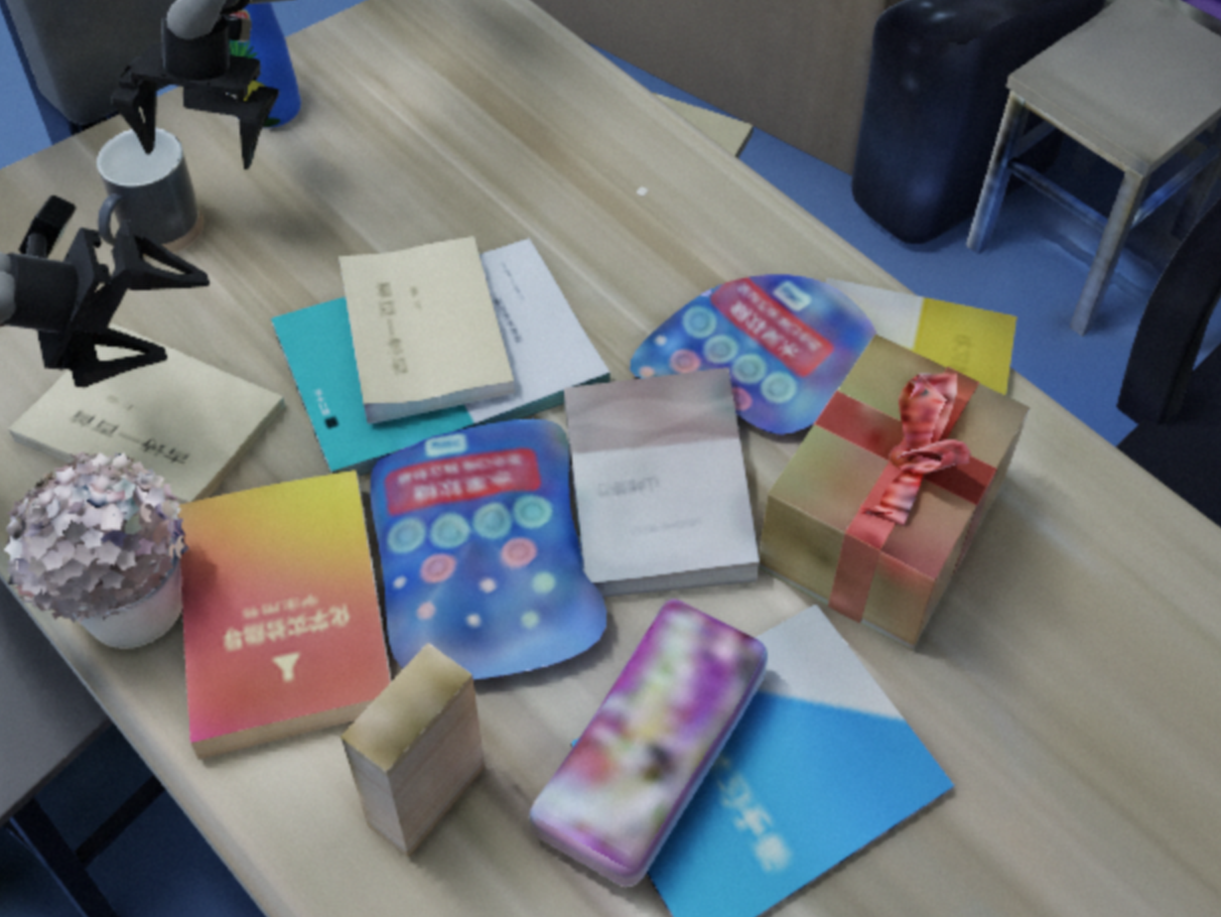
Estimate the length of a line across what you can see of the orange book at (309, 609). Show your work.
Physical span ≈ 15.5 cm
Endpoints: (183, 630), (378, 598)
Span in pixels = √((378 - 183)² + (630 - 598)²) = 198 px
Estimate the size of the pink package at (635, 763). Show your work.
Physical span ≈ 21.6 cm
Endpoints: (576, 860), (723, 621)
Span in pixels = √((723 - 576)² + (860 - 621)²) = 281 px
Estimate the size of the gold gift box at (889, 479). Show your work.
Physical span ≈ 23.8 cm
Endpoints: (824, 604), (949, 366)
Span in pixels = √((949 - 824)² + (604 - 366)²) = 269 px
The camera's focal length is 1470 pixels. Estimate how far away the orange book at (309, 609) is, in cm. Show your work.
Distance from the camera = focal length · physical span / span in pixels = 1470 · 15.5 / 198 = 115.1 cm
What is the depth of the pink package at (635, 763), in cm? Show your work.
Distance from the camera = focal length · physical span / span in pixels = 1470 · 21.6 / 281 = 113.0 cm
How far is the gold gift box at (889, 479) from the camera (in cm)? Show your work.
Distance from the camera = focal length · physical span / span in pixels = 1470 · 23.8 / 269 = 130.1 cm
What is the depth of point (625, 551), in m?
1.285
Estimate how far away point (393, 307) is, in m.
1.425
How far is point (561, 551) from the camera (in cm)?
127.6
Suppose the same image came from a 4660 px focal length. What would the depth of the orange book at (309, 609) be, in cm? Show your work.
Distance from the camera = focal length · physical span / span in pixels = 4660 · 15.5 / 198 = 364.8 cm
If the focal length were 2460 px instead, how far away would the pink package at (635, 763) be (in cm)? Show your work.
Distance from the camera = focal length · physical span / span in pixels = 2460 · 21.6 / 281 = 189.1 cm
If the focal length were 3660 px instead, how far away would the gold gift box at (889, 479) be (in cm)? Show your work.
Distance from the camera = focal length · physical span / span in pixels = 3660 · 23.8 / 269 = 323.8 cm
